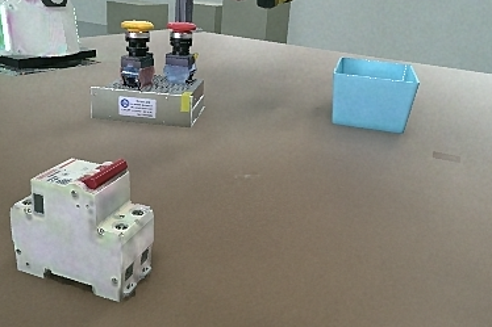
Please identify which of the white circuit breaker and the yellow button seen at (140, 65) is nearest the camera. -> the white circuit breaker
What's the camera's distance to the blue box? A rough figure will do. -> 0.59 metres
how wide the white circuit breaker is? A rough figure will do. -> 0.08 metres
